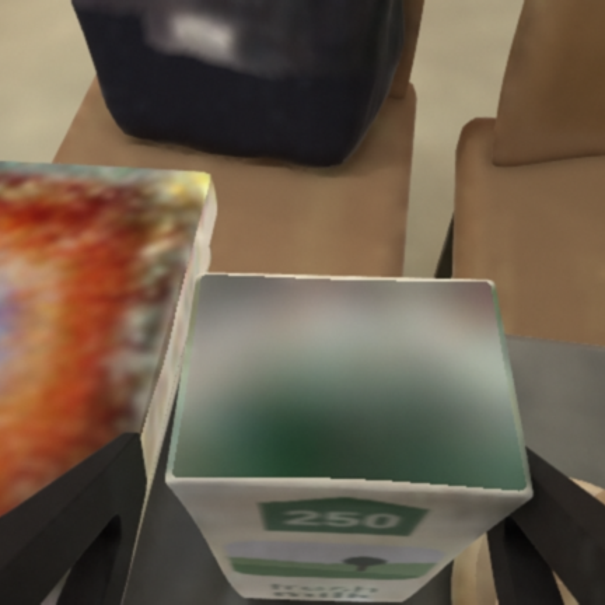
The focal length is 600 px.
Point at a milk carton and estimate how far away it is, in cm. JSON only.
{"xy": [385, 485], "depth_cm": 8.5}
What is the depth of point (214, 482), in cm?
8.5
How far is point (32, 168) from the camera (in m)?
0.23
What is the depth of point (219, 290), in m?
0.10
